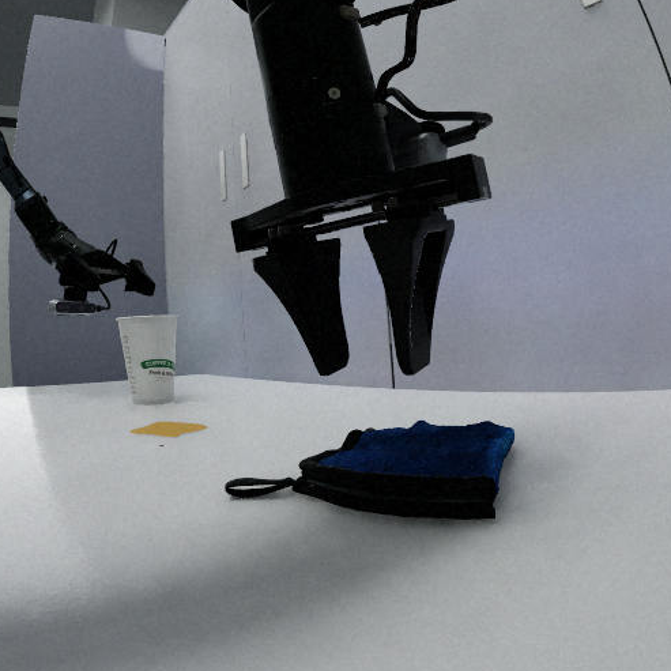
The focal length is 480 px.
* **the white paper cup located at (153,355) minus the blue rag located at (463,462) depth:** 37.1 cm
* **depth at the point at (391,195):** 21.2 cm
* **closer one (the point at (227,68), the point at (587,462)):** the point at (587,462)
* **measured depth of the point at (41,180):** 106.4 cm
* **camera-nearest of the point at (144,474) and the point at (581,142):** the point at (144,474)
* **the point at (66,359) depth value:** 111.2 cm
